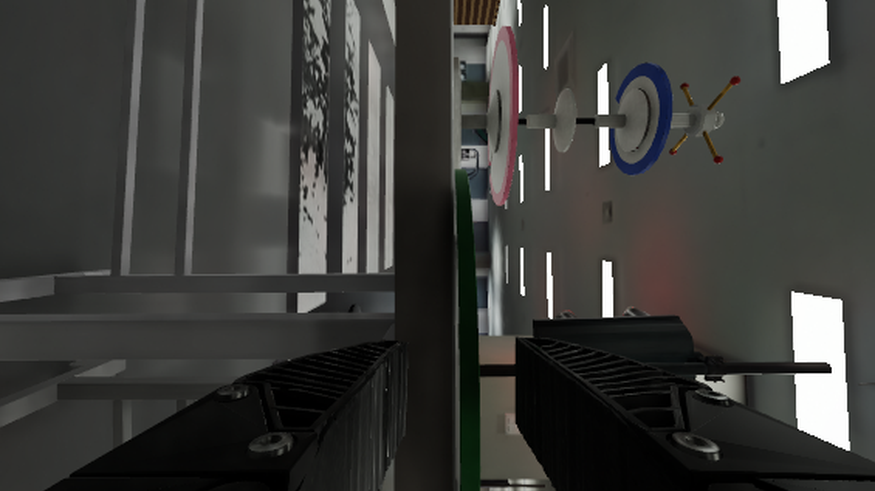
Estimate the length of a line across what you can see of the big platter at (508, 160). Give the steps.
Real size ≈ 20.3 cm
Opposite edges: (501, 205), (506, 26)
Size in the image = √((506 − 501)² + (205 − 26)²) = 179 px
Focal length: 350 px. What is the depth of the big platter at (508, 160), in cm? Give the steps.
Depth = focal length × real size ÷ size in the image = 350 × 20.3 ÷ 179 = 39.7 cm
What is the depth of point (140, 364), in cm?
85.4
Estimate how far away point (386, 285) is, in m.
0.593
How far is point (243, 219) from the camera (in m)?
1.288
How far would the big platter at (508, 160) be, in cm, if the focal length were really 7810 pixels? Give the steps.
Depth = focal length × real size ÷ size in the image = 7810 × 20.3 ÷ 179 = 885.7 cm
